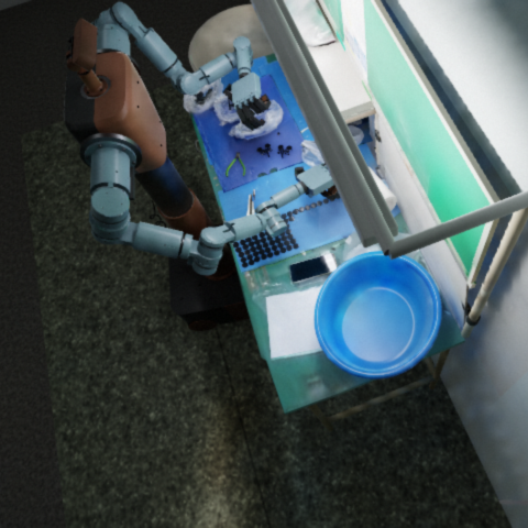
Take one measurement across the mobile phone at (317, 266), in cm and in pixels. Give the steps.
Physical size ≈ 16.6 cm
Opposite edges: (290, 274), (336, 261)
Apparent size = √((336 - 290)² + (274 - 261)²) = 48 px
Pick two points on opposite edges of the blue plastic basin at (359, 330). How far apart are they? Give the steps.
Physical size ≈ 38.0 cm
Opposite edges: (315, 303), (439, 327)
Apparent size = √((439 - 315)² + (327 - 303)²) = 126 px
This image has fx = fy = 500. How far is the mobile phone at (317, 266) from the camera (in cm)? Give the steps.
Distance from the camera = focal length × physical size / apparent size = 500 × 16.6 / 48 = 172.9 cm
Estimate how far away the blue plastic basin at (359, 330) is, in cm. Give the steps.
Distance from the camera = focal length × physical size / apparent size = 500 × 38.0 / 126 = 150.8 cm
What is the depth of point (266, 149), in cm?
194.5
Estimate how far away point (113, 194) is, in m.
1.34
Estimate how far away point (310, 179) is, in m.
1.70
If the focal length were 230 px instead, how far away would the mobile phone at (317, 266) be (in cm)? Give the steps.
Distance from the camera = focal length × physical size / apparent size = 230 × 16.6 / 48 = 79.5 cm
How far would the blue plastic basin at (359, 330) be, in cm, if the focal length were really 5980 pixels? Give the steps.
Distance from the camera = focal length × physical size / apparent size = 5980 × 38.0 / 126 = 1803.5 cm
